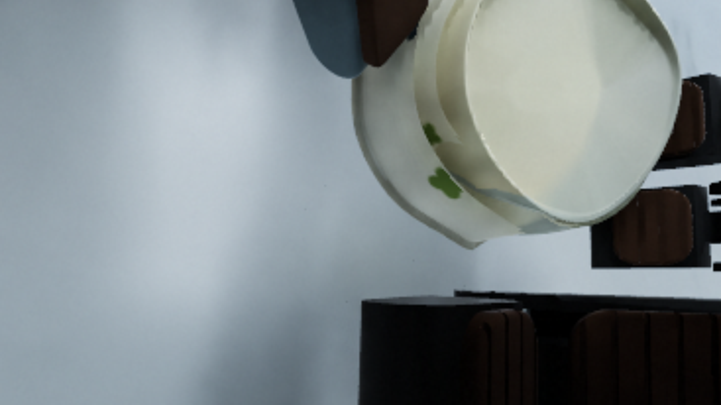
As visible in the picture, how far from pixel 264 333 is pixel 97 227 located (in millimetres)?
67

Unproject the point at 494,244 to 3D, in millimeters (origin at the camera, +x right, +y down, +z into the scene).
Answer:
(60, 20, 196)

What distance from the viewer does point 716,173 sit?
253mm

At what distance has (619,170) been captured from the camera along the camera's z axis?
0.321 feet

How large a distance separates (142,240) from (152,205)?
0.013 metres

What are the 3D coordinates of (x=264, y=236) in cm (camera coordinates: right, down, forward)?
(-3.6, 1.4, 16.9)

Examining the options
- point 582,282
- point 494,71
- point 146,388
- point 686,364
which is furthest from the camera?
point 582,282

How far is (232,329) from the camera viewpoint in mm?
155

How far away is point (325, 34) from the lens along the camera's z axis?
0.085 meters

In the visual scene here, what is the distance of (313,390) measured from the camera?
0.155 metres

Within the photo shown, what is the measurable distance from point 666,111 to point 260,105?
0.140 metres

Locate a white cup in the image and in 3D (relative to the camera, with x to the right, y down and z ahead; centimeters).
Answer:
[535,81], at (3.6, -2.4, 9.3)

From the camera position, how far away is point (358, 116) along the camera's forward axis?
0.352 feet

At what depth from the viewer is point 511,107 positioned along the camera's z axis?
0.301ft

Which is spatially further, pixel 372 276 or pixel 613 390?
pixel 372 276

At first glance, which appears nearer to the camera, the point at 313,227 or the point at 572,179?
the point at 572,179

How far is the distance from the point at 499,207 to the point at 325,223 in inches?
3.58

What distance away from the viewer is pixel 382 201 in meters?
0.187
